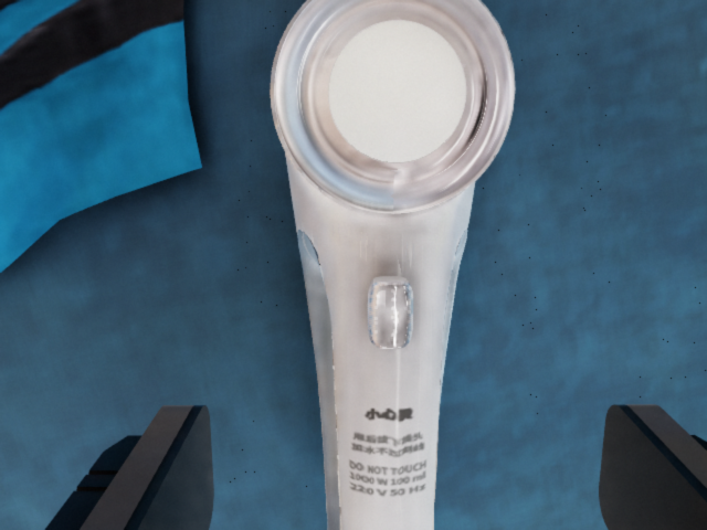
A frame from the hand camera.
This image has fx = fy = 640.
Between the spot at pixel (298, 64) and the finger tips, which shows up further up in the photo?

the spot at pixel (298, 64)

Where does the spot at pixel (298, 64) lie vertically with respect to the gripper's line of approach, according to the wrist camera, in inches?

up: 2.7 in

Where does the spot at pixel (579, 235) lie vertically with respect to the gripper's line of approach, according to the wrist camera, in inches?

up: 0.4 in

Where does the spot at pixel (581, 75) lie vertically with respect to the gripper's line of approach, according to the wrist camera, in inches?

up: 2.8 in

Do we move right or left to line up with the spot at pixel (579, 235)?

right

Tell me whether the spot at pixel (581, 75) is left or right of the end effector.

right

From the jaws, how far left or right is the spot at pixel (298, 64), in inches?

left: 0.8 in

